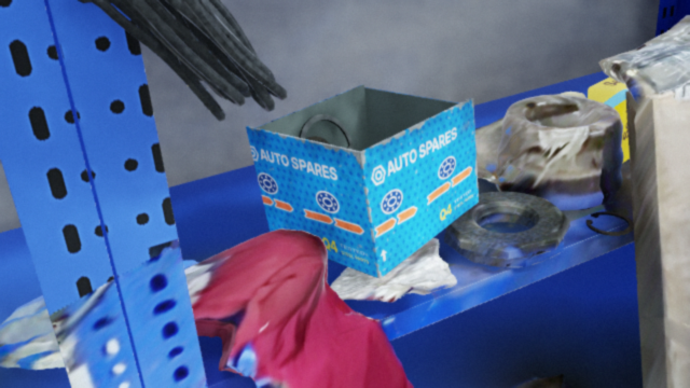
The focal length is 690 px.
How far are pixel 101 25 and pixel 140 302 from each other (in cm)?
18.5

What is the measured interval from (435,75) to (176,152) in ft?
1.37

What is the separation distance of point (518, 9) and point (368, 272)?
69.3cm

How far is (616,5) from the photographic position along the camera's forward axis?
120.1cm

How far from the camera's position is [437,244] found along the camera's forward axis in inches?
24.93

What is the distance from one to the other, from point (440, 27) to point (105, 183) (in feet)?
2.40

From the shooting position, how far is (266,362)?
533mm

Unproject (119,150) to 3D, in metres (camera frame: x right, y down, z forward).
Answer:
(-0.138, -0.027, 0.421)

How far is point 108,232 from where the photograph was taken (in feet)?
1.43

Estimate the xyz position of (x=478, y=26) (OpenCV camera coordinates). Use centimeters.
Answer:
(20.8, -26.2, 107.9)

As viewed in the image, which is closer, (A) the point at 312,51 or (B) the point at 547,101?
(B) the point at 547,101

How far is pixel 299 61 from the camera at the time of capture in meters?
0.96

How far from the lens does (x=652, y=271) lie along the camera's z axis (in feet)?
2.29

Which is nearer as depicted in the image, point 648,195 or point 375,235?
point 375,235

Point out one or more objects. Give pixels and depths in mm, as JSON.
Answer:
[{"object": "dark circlip", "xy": [630, 225], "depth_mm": 697}, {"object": "blue cardboard box", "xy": [418, 185], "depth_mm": 575}, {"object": "large circlip", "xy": [327, 118], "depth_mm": 662}, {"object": "dark octagonal nut", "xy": [480, 237], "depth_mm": 647}]

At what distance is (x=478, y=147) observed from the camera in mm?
832

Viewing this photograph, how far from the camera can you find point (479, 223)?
2.337 feet

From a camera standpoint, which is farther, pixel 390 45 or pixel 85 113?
pixel 390 45
